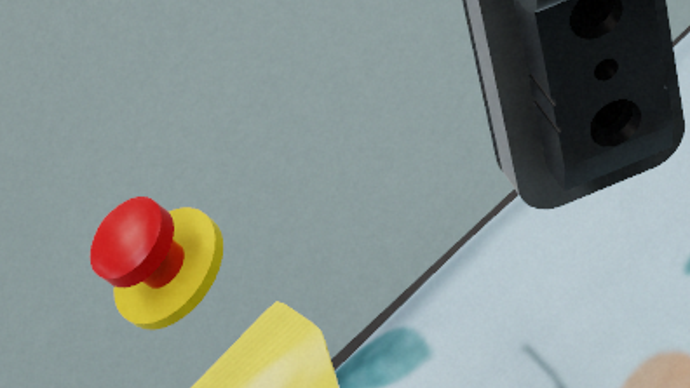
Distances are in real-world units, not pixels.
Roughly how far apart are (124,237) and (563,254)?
2.171 feet

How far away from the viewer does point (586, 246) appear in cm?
62.0

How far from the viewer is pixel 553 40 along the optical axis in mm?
315

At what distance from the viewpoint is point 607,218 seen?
0.620 meters

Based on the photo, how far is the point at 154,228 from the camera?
126.3cm

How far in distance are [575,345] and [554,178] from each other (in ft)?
0.913

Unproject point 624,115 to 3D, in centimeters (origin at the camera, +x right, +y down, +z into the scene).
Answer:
(3.2, -0.9, 32.7)

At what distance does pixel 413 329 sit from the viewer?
64.1cm

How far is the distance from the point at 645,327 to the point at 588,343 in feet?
0.047

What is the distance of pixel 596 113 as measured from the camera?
32.9 cm

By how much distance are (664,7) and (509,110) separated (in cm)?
2.1

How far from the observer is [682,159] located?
0.615 meters

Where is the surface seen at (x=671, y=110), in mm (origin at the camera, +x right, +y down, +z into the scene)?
(38, -10, 327)

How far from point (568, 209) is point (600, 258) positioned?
0.018 metres

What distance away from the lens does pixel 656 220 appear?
611 mm

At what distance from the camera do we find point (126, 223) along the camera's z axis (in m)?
1.273

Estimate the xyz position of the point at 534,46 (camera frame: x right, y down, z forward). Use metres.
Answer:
(0.021, -0.017, 0.317)

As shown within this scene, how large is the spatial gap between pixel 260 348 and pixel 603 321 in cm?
10.8
